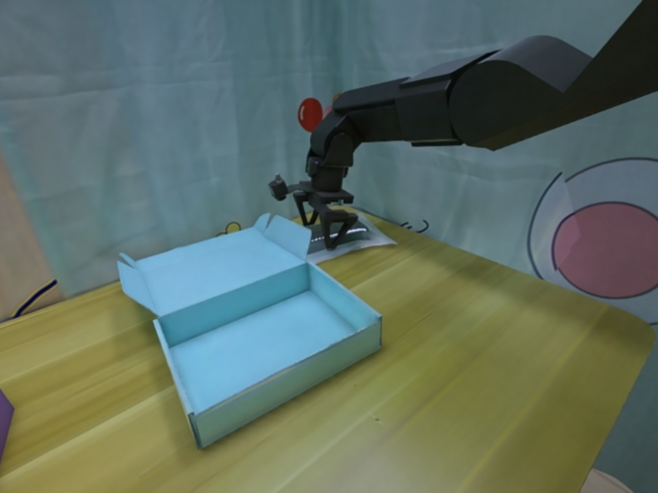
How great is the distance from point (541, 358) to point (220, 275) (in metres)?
0.415

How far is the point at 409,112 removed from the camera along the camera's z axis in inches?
18.08

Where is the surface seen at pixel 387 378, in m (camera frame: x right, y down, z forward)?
(0.063, 0.145, 0.387)

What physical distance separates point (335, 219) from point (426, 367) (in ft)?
0.897

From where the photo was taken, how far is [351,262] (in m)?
0.606

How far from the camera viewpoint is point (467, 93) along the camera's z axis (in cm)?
39.0

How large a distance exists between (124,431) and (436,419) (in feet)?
1.004

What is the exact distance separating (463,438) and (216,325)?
0.311 m

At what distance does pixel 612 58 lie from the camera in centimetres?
29.1

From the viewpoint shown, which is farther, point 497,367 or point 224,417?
point 497,367

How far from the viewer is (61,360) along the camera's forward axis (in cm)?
41.5

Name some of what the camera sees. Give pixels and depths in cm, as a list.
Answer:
- light blue mailer box [225,363]: 40.5 cm

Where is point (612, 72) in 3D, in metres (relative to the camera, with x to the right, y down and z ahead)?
(0.226, -0.140, 0.295)

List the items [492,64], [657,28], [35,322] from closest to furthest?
[657,28]
[492,64]
[35,322]

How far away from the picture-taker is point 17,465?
0.302 meters

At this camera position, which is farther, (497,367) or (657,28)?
(497,367)

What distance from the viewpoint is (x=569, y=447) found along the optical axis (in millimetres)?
320

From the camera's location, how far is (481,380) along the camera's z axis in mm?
383
